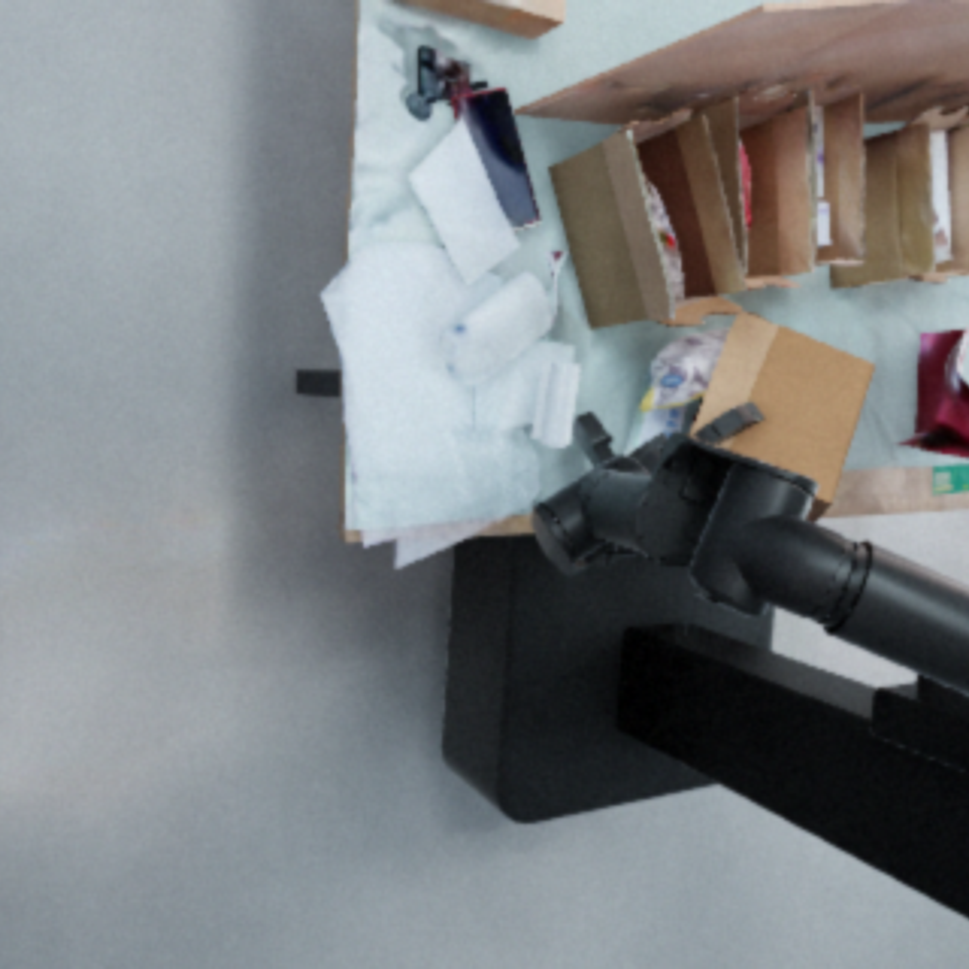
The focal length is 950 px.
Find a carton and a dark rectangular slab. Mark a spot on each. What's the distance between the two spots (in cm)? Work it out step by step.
Carton: at (625, 277), depth ≈ 113.6 cm
Dark rectangular slab: at (495, 137), depth ≈ 113.2 cm
Gap across the image ≈ 22.6 cm
Depth gap = 113.6 - 113.2 = 0.4 cm
Distance = √(gap across the image² + depth gap²) = √(22.6² + 0.4²) = 22.6 cm
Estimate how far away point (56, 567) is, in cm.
139.7
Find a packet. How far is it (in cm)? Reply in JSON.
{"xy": [940, 358], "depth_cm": 157.9}
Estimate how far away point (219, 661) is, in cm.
154.2
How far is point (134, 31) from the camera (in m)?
1.383
